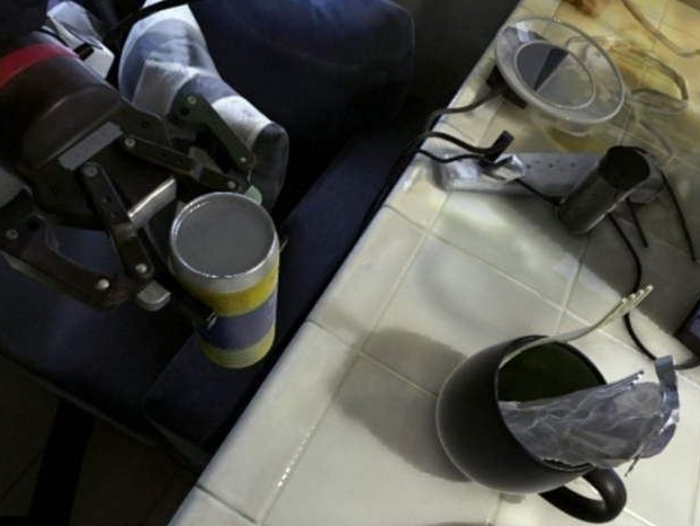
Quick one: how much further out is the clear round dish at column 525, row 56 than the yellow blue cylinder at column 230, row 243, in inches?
14.4 in

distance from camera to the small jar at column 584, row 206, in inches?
18.9 in

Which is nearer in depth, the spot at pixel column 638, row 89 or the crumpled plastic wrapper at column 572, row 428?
the crumpled plastic wrapper at column 572, row 428

